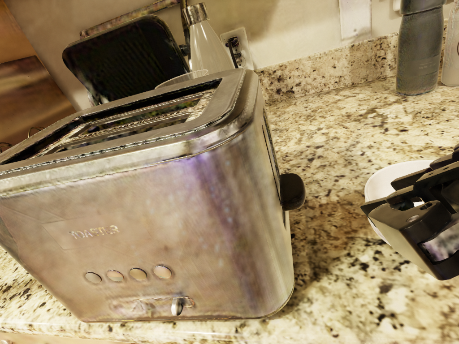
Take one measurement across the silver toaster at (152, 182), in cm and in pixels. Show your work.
True span ~ 23.9 cm
Opposite edges: (150, 90), (155, 321)
Span in the image = sqrt((155 - 150)**2 + (321 - 90)**2) = 231 px
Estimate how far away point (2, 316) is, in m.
0.347
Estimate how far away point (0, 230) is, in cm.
20.8
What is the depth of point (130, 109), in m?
0.301
